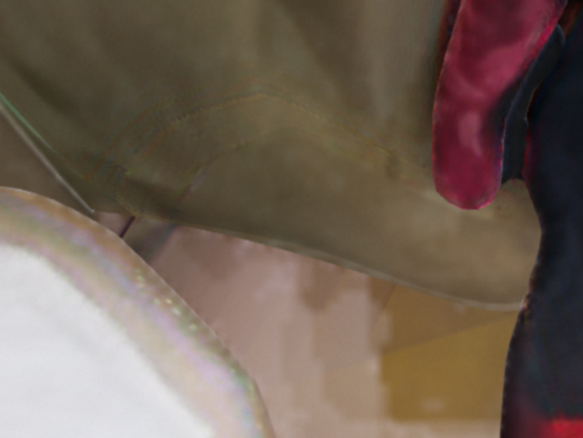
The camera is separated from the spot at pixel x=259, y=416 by 0.147 meters.
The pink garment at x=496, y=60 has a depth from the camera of 0.210 meters.
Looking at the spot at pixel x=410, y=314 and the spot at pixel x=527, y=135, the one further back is the spot at pixel x=410, y=314.
